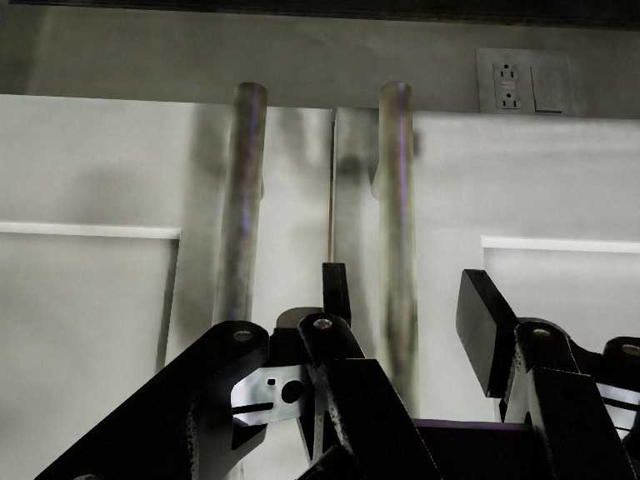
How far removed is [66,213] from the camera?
0.674 feet

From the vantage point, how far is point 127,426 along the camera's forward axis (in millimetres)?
89

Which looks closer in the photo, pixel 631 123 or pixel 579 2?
pixel 631 123

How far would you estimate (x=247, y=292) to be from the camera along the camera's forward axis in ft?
0.540

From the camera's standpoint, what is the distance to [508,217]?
0.212 metres

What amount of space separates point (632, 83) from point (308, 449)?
26.10 inches

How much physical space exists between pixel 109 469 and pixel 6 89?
636mm

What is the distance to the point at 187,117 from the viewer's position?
0.221 metres

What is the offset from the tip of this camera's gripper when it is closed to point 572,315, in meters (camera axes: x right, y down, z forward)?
(0.074, 0.013, 0.038)

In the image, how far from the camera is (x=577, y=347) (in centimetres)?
12.9

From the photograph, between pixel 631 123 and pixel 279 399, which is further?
pixel 631 123

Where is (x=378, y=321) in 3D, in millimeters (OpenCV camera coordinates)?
(22, 30, 197)

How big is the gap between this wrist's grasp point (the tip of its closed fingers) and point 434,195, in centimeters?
5.8

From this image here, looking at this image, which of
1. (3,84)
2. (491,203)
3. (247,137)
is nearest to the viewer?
(247,137)

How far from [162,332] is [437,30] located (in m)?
0.557

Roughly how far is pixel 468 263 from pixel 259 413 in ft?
0.376

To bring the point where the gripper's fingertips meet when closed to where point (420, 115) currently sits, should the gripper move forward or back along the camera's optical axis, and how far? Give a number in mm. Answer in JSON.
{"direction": "forward", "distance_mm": 54}

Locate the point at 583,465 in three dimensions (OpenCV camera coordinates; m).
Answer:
(0.040, 0.034, 0.080)

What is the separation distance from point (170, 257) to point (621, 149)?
0.626ft

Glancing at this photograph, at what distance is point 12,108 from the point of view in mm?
219

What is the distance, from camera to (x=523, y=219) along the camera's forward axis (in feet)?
0.695

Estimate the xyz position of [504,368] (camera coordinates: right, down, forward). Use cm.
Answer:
(4.7, 3.3, 13.6)

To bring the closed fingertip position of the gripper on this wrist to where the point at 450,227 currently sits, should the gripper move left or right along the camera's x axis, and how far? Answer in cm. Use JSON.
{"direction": "right", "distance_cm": 2.6}

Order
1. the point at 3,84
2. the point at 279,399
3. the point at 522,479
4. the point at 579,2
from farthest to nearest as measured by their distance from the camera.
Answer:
the point at 579,2 > the point at 3,84 > the point at 279,399 > the point at 522,479

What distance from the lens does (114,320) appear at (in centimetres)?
20.2

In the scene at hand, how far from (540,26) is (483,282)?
0.597 metres
